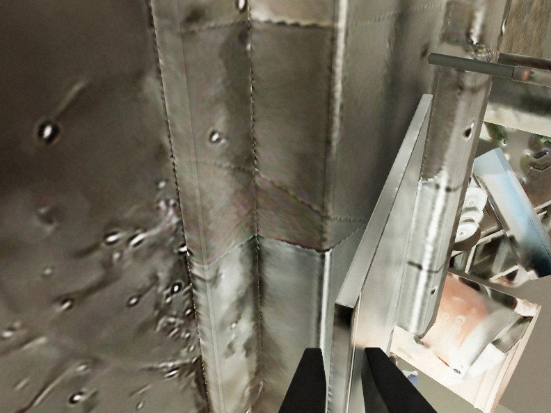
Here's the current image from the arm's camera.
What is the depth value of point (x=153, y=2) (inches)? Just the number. 5.1
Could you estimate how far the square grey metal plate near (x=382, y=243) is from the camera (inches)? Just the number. 4.1
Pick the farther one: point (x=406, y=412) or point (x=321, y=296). point (x=321, y=296)
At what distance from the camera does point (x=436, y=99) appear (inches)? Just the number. 7.5
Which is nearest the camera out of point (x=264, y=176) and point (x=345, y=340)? point (x=345, y=340)
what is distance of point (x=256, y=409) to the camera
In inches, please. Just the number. 9.8
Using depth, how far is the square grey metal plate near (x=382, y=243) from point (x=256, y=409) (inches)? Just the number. 7.1
